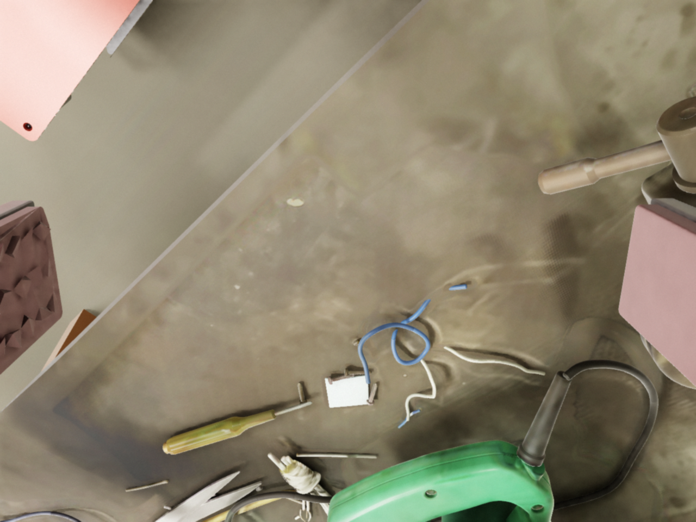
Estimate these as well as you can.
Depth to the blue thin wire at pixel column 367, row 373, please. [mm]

In camera coordinates, the blue thin wire at pixel column 367, row 373 has a depth of 417 mm.

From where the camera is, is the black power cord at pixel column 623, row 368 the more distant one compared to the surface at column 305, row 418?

Nope

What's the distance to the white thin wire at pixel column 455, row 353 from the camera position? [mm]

The white thin wire at pixel column 455, row 353 is at a depth of 444 mm.

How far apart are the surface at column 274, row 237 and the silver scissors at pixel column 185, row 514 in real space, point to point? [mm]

The straight-line distance between the surface at column 274, row 237 and the silver scissors at pixel column 185, row 514 is 331 mm.

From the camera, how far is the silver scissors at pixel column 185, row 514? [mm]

Seen from the camera, the silver scissors at pixel column 185, row 514 lies at a depth of 557 mm.

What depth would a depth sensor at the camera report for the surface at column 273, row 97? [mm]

The range from the camera to the surface at column 273, row 97 is 1089 mm.

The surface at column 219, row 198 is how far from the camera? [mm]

The camera is separated from the surface at column 219, row 198 by 375 mm.

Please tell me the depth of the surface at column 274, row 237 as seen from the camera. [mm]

Looking through the camera, the surface at column 274, row 237 is about 378 mm away.

